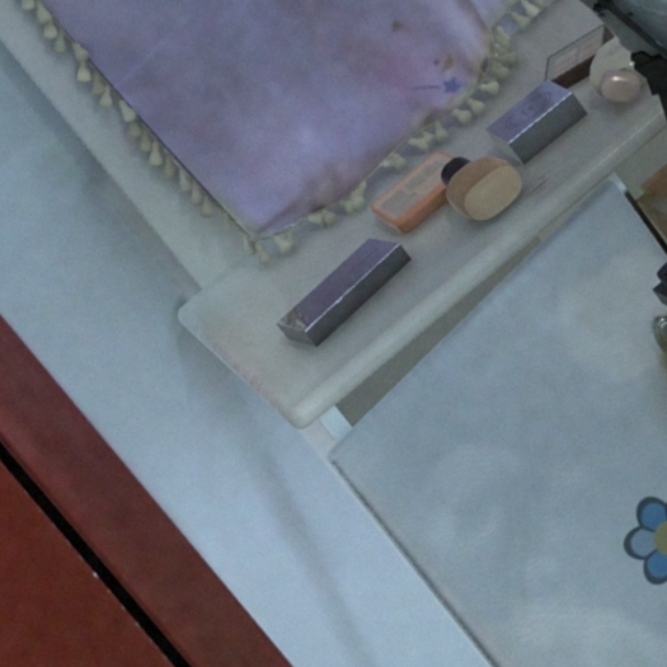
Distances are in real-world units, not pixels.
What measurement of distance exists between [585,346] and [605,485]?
4.41 inches

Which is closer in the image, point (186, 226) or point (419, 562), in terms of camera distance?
point (419, 562)

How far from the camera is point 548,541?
2.089 m

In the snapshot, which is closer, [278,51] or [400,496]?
[400,496]

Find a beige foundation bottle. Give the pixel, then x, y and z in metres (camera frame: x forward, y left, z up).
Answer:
(479,193), at (2.045, -0.109, 0.104)

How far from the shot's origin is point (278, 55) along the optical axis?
225.9 centimetres

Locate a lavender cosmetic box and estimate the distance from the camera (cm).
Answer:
[521,132], 210.1 cm

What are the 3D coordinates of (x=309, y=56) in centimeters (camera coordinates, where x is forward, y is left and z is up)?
(227.7, 2.0, 23.0)

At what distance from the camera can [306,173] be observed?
227.9cm

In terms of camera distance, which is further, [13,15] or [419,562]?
[13,15]

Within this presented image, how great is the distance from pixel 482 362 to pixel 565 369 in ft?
0.219

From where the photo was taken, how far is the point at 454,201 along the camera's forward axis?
2073 mm

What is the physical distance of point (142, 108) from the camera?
2289mm

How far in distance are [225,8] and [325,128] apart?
0.132 meters

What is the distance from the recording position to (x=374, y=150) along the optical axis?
229.4 centimetres

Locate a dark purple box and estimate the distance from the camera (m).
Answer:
[366,268], 2.093 m

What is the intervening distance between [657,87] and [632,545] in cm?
50.5

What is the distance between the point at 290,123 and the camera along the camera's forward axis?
226.2 cm

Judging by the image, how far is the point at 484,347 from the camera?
2040mm

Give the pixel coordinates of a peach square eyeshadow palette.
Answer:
(393, 206)

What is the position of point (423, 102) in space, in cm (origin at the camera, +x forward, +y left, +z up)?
(227.9, -7.5, 19.2)
